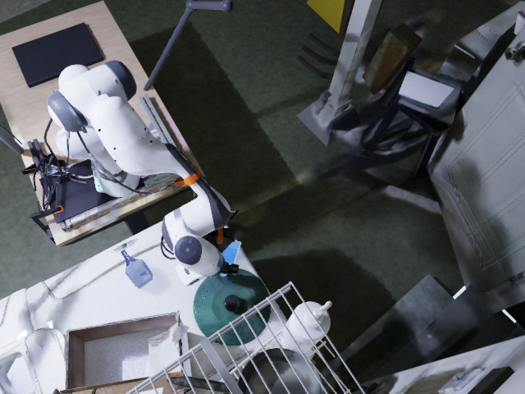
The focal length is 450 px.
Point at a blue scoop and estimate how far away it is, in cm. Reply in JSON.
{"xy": [134, 272], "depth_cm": 145.9}
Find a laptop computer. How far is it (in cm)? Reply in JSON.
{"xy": [59, 47], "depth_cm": 200.9}
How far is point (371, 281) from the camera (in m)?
2.456
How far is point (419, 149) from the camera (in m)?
2.854
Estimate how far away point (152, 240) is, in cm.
153.8
